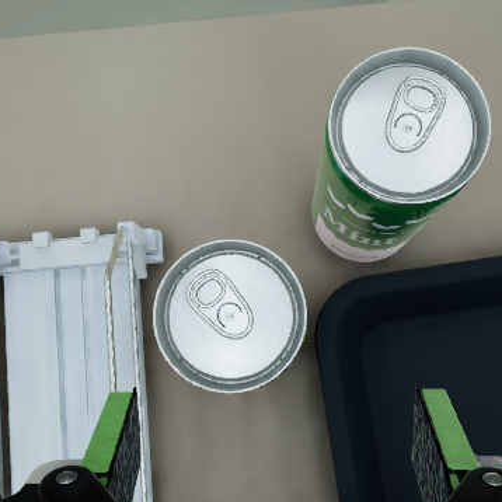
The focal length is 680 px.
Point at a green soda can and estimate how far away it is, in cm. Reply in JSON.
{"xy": [379, 150], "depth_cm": 22.0}
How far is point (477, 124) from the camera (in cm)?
22.3
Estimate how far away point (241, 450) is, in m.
0.34
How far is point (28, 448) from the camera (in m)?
0.33
